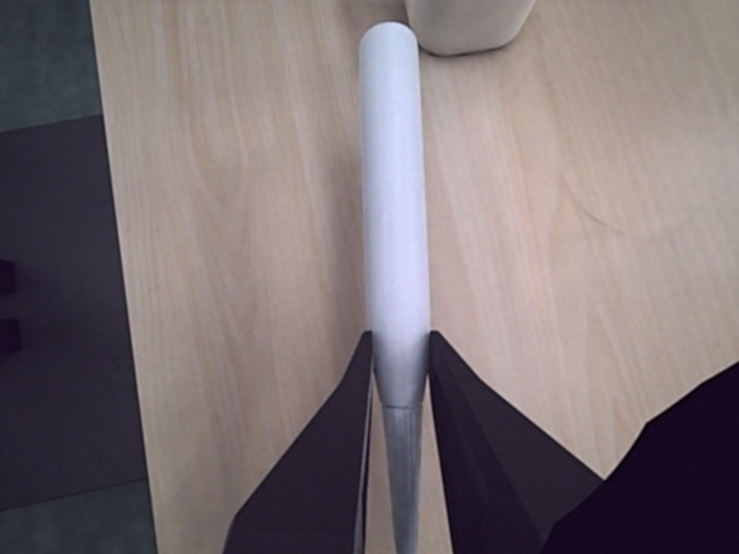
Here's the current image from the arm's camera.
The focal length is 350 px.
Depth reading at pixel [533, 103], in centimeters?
21.3 centimetres.

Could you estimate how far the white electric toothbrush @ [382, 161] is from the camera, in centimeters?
12.8 centimetres.

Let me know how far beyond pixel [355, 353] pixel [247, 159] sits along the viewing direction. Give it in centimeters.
9.9 centimetres.

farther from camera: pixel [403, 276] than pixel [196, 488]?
Nope.

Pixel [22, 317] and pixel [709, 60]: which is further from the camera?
Pixel [22, 317].

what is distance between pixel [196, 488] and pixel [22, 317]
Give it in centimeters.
59.3 centimetres.

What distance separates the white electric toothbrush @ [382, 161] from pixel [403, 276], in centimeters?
4.4 centimetres.

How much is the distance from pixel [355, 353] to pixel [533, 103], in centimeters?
19.9 centimetres.

